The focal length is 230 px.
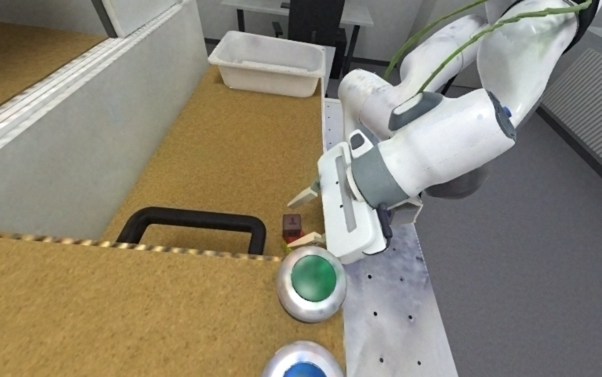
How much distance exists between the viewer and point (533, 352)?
4.368 feet

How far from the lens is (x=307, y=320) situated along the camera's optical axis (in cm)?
21.2

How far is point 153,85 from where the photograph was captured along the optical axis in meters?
0.603

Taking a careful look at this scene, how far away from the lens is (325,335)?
0.752ft

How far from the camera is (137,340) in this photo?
0.699ft

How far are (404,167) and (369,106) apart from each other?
0.303 metres

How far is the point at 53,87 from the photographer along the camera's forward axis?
383 millimetres

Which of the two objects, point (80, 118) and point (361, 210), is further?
point (80, 118)

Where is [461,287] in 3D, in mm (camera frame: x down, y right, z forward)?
(657, 1063, 1522)

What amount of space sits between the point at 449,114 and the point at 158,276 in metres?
0.364

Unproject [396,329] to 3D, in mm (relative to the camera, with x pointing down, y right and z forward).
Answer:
(373, 253, 609)

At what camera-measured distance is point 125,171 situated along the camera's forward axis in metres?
0.533

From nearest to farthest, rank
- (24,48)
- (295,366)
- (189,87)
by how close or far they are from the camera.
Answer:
1. (295,366)
2. (24,48)
3. (189,87)

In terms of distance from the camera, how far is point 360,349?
575 millimetres

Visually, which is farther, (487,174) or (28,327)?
(487,174)

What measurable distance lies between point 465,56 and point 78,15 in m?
0.845

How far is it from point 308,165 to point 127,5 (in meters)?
0.559
